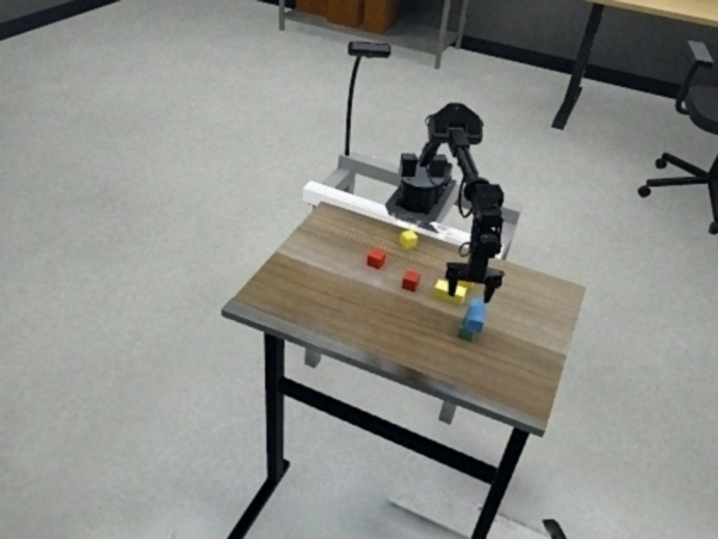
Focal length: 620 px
In this image, the depth of the blue rectangular block seen at <474, 316> is roughly 1148 millimetres.
In this image, the depth of pixel <543, 426> is roughly 1029 millimetres.
Checking pixel <473, 229> against pixel <300, 268>, the one with less depth is pixel <473, 229>.
Depth comparison of pixel <375, 348> and pixel <446, 195>: the farther is pixel <446, 195>.
Pixel <527, 414> sits 1045 millimetres from the camera.
In camera coordinates, pixel <471, 326> has a depth of 1150 millimetres.
